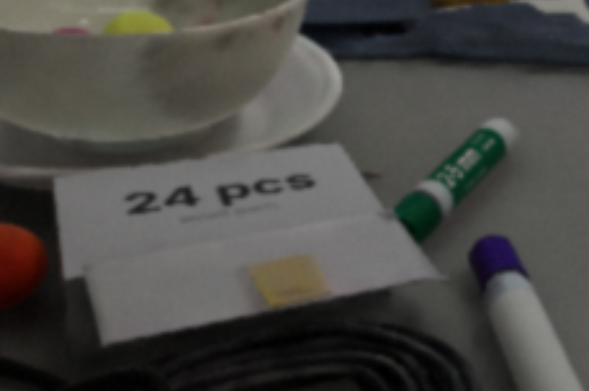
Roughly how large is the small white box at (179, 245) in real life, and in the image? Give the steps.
Real size ≈ 11.8 cm
Edge pixels: (59, 270), (382, 205)
Apparent size = √((382 - 59)² + (270 - 205)²) = 329 px
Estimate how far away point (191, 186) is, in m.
0.435
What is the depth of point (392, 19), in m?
0.679
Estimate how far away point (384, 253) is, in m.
0.397
